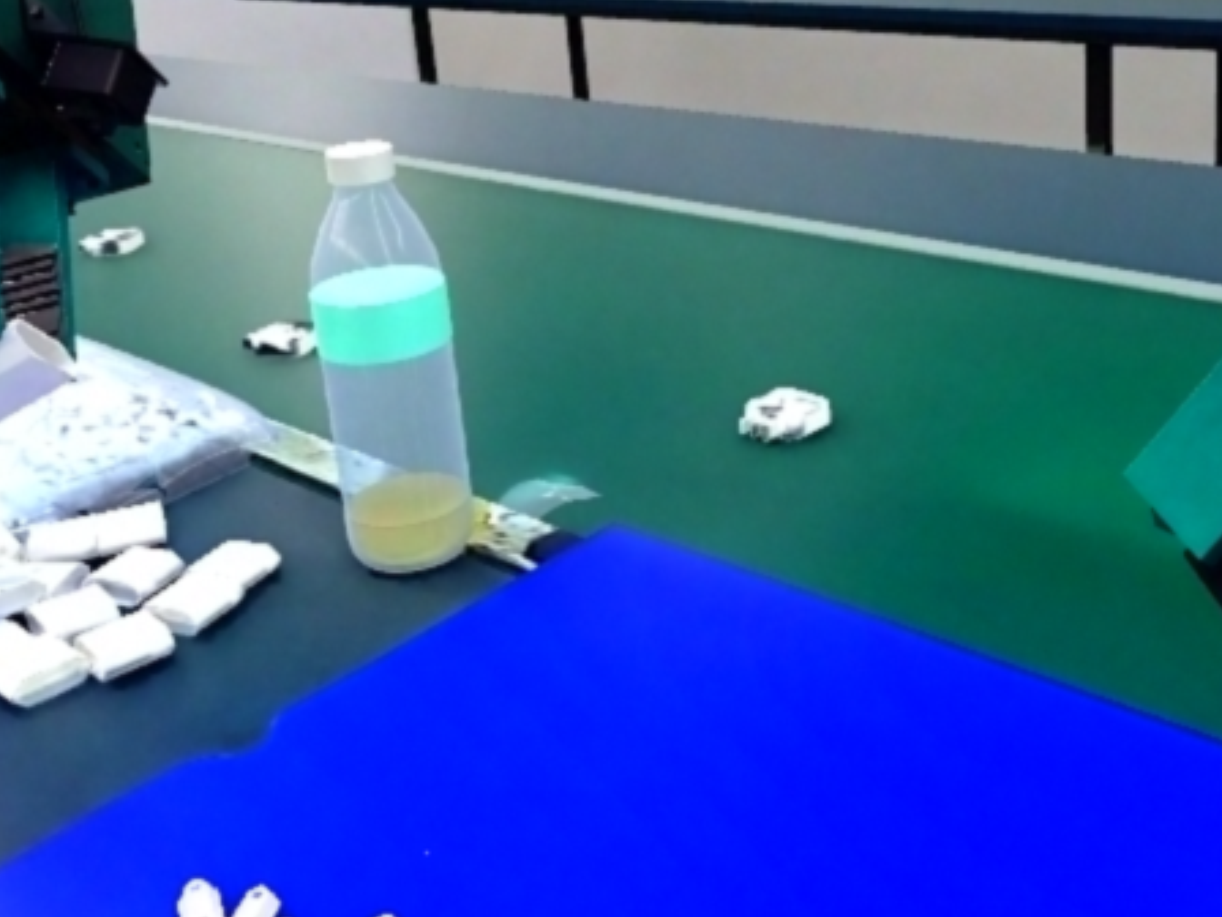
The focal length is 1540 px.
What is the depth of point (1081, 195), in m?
1.332
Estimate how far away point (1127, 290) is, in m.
1.069
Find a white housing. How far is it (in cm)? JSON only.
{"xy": [28, 369], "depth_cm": 44.6}
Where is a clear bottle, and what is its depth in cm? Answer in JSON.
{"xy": [377, 312], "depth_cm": 69.4}
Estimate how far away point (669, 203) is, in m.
1.384
